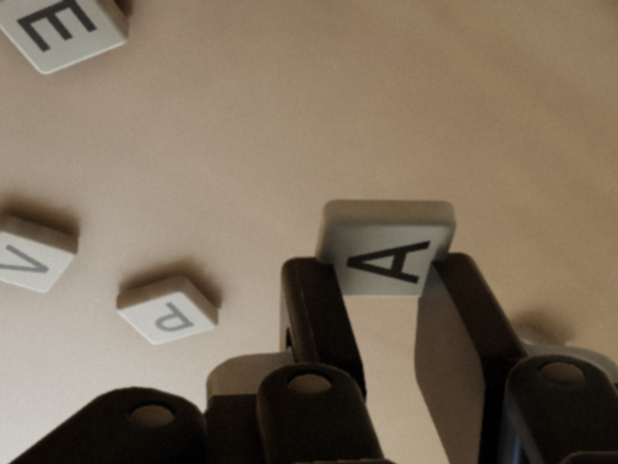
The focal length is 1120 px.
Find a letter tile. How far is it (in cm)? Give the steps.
Location: (364, 238)
Edge pixels: (316, 247), (448, 249)
Apparent size = √((448 - 316)² + (249 - 247)²) = 132 px
Real size ≈ 1.9 cm
Distance = focal length · real size / apparent size = 1120 · 1.9 / 132 = 16.1 cm
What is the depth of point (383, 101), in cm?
21.3
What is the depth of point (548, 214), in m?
0.241
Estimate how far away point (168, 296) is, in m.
0.259
